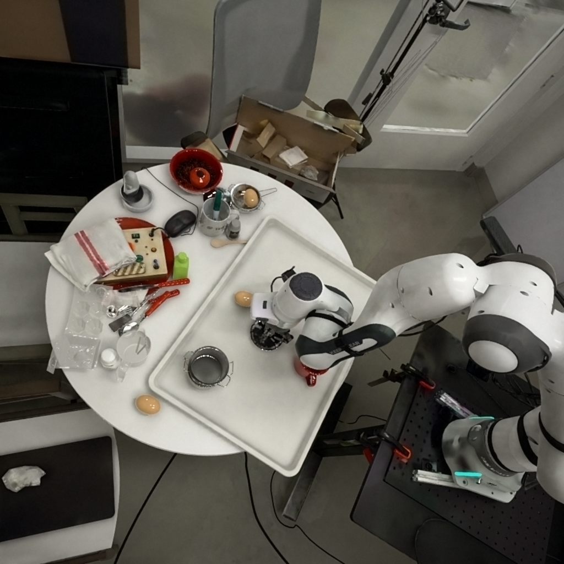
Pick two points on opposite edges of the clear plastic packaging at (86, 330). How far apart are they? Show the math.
Real size ~ 9.2 cm
Edge pixels: (66, 326), (103, 335)
Size in the image = sqrt((103 - 66)**2 + (335 - 326)**2) = 38 px
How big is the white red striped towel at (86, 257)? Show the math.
Real size ~ 19.8 cm
Edge pixels: (59, 272), (125, 237)
Size in the image = sqrt((125 - 59)**2 + (272 - 237)**2) = 75 px
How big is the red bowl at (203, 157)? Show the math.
Real size ~ 16.5 cm
Edge pixels: (177, 152), (214, 188)
Size in the image = sqrt((214 - 177)**2 + (188 - 152)**2) = 52 px
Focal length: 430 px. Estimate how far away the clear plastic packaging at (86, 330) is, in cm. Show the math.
Depth = focal length * real size / size in the image = 430 * 9.2 / 38 = 104.1 cm
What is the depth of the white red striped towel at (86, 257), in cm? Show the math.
Depth = focal length * real size / size in the image = 430 * 19.8 / 75 = 113.5 cm
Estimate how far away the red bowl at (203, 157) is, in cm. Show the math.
Depth = focal length * real size / size in the image = 430 * 16.5 / 52 = 136.4 cm
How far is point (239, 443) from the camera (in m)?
1.09
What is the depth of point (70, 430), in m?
1.32
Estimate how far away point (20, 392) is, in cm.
114.8
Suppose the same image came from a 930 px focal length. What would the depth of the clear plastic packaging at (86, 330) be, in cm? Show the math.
Depth = focal length * real size / size in the image = 930 * 9.2 / 38 = 225.2 cm
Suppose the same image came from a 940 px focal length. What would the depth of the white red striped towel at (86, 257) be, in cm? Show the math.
Depth = focal length * real size / size in the image = 940 * 19.8 / 75 = 248.2 cm
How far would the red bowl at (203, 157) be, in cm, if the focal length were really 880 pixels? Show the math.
Depth = focal length * real size / size in the image = 880 * 16.5 / 52 = 279.2 cm
